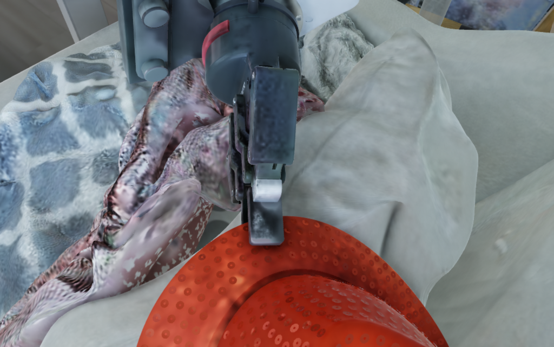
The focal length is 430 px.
camera distance difference the spot at [124, 171] vs the spot at [353, 295]: 127 mm.
the spot at [540, 57] or the spot at [342, 32] farther away: The spot at [342, 32].
depth reading for the spot at [286, 315]: 215 mm.
range to the spot at [229, 293]: 251 mm.
real distance the spot at [342, 32] to the spot at [286, 315]: 556 mm.
the spot at [277, 246] z distance from camera: 275 mm.
